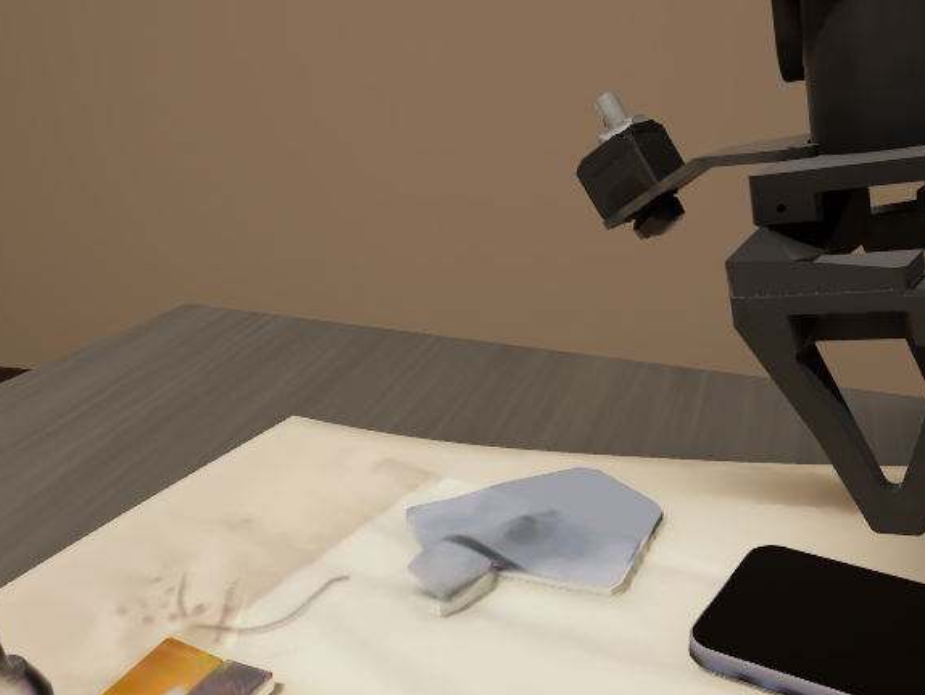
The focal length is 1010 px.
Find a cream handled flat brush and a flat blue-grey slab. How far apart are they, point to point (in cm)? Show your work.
Cream handled flat brush: pixel (195, 687), depth ≈ 32.9 cm
Flat blue-grey slab: pixel (482, 536), depth ≈ 42.1 cm
Offset across the image ≈ 9.4 cm
Depth offset = 42.1 − 32.9 = 9.2 cm
Straight-line distance = √(offset across the image² + depth offset²) = √(9.4² + 9.2²) = 13.2 cm
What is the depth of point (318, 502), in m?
0.457
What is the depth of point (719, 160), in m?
0.300
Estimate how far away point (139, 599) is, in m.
0.385
